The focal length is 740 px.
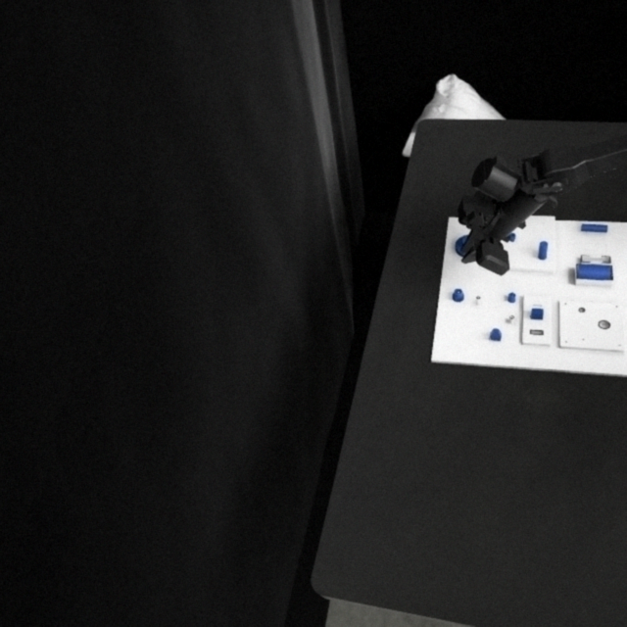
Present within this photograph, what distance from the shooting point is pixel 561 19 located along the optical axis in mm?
2139

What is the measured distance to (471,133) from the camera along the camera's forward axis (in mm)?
1774

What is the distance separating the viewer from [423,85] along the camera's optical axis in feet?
7.905

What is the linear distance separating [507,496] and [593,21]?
155.5 centimetres

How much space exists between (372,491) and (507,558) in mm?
233

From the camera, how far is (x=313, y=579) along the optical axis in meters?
1.136

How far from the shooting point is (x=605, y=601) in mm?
1056

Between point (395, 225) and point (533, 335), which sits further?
point (395, 225)

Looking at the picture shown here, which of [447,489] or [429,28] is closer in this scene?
[447,489]

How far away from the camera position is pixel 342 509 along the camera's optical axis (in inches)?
47.36

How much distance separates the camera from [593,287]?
141.4 cm

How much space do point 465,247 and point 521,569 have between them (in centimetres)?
61.4

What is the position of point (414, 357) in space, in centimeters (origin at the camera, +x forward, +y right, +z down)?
(137.7, 18.9, 8.1)

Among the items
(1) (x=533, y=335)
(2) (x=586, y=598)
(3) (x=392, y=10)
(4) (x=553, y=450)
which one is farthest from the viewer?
(3) (x=392, y=10)

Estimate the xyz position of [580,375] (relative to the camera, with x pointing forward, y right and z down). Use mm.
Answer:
(1300, 469, 109)

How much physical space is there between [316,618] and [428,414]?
90.6cm

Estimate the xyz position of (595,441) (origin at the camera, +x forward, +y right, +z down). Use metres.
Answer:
(1.216, 0.463, 0.210)

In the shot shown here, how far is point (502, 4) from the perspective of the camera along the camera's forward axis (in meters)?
2.147

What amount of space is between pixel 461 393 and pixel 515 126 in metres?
0.774

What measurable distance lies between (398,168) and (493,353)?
1479 millimetres

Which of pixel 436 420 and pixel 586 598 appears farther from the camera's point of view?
pixel 436 420

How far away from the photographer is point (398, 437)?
1274 millimetres

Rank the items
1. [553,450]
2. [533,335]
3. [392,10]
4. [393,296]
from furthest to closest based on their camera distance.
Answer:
[392,10] > [393,296] > [533,335] > [553,450]
